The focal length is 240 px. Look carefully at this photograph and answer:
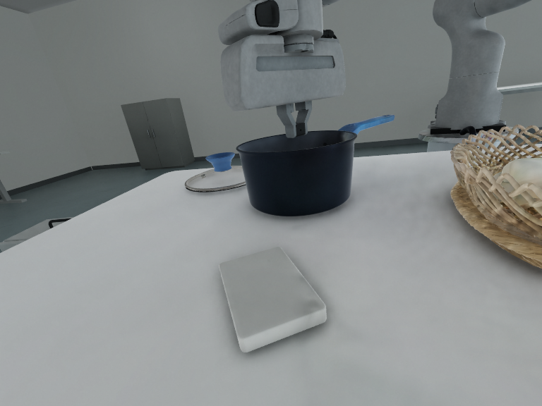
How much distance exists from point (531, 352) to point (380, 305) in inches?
2.95

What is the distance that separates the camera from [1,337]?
18.3 centimetres

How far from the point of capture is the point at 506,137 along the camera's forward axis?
0.340m

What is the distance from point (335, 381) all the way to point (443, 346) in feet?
0.219

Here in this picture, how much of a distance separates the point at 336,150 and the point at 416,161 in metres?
0.288

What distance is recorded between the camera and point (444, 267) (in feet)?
0.641

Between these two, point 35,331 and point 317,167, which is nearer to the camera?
point 35,331

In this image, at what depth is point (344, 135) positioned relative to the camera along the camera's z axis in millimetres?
364

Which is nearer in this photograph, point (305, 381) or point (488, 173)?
point (305, 381)

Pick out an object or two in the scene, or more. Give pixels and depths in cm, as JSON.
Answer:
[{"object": "glass lid", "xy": [222, 164], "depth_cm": 48.7}, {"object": "dark blue saucepan", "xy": [281, 169], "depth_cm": 28.5}, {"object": "basket", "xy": [471, 198], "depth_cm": 26.2}]

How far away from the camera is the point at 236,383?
13.2 centimetres

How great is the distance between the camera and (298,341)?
5.93 inches

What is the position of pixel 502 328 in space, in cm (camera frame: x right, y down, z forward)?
(13.9, 7.5, 14.3)

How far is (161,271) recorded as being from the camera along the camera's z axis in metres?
0.238

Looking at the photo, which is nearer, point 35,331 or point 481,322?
point 481,322

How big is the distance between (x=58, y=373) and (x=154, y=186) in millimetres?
441

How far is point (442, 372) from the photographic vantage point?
4.92 inches

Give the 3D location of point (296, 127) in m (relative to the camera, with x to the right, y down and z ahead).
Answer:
(0.037, -0.109, 0.343)
